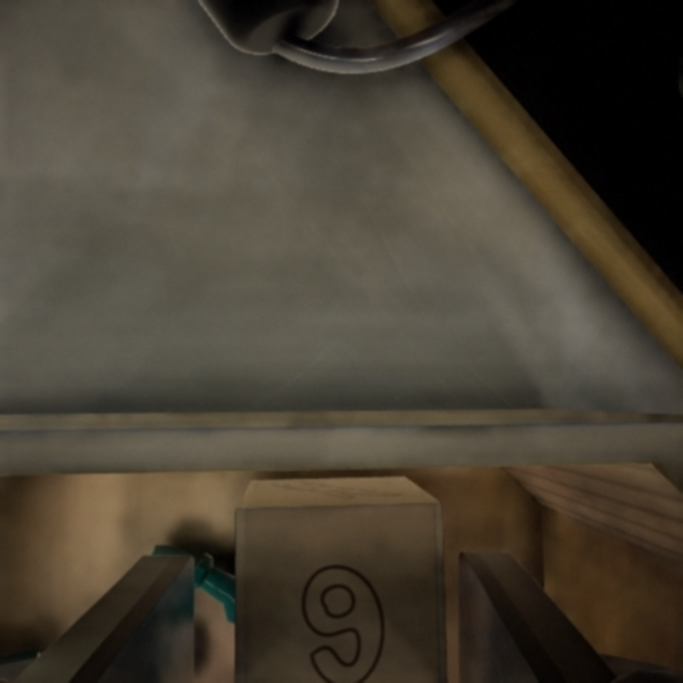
how far away is pixel x=600, y=119 from the camera in this shot
a) 15.9 centimeters b) 11.2 centimeters c) 22.7 centimeters d) 7.8 centimeters
-> b)
What is the true 3D distance from pixel x=371, y=548 to pixel x=596, y=163?
a) 13.2 centimeters b) 5.1 centimeters c) 8.2 centimeters d) 21.2 centimeters
-> c)
Depth comparison between pixel x=494, y=34 and pixel x=412, y=676: which is farther?
a) pixel x=494, y=34 b) pixel x=412, y=676
-> a)
distance camera pixel x=371, y=548
a) 2.6 centimeters b) 4.7 centimeters c) 1.5 centimeters d) 8.3 centimeters
-> d)
How far from the camera would you say pixel x=582, y=615 is?
a) 9.9 centimeters b) 15.3 centimeters c) 23.6 centimeters
-> a)
How far off is pixel x=100, y=24 from whoever took this picture?
a) 12.2 centimeters b) 5.6 centimeters
-> a)
